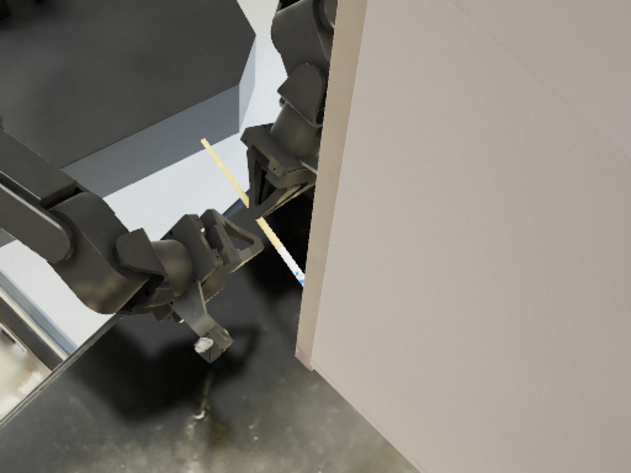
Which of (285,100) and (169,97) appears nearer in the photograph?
(285,100)

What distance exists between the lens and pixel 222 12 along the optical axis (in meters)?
2.679

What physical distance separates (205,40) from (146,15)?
0.101 m

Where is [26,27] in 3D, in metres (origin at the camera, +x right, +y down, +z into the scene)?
(-0.449, -0.324, 2.656)

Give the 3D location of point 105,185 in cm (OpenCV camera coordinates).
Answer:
(-33.8, -8.2, 274.9)

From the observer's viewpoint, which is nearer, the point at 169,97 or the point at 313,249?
the point at 313,249

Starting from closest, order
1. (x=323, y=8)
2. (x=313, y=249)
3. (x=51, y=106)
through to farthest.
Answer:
1. (x=313, y=249)
2. (x=323, y=8)
3. (x=51, y=106)

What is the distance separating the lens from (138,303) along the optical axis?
1668mm

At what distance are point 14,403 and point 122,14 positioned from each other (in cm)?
81.4

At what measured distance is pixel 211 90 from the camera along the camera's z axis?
103.84 inches

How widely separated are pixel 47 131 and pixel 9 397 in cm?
63.9

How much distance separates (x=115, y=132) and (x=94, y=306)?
1.004 metres

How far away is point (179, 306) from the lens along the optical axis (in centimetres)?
169.8

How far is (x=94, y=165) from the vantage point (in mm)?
2647

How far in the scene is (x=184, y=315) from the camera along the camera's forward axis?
1.694 m

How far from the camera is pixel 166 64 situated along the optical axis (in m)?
2.647

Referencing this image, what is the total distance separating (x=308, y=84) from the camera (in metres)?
1.693
